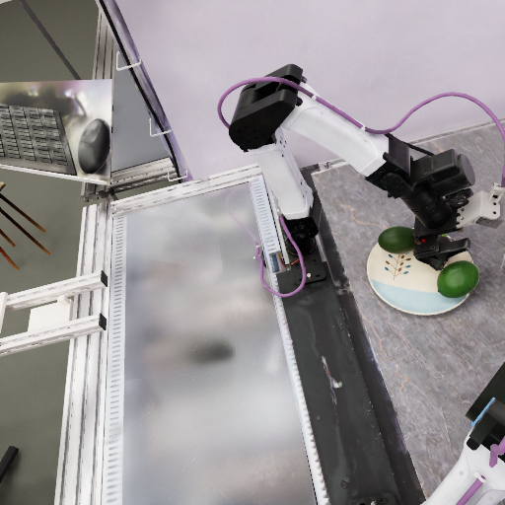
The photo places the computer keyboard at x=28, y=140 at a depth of eight hundred thirty-one millimetres.
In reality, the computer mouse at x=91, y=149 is fifty-five millimetres wide.
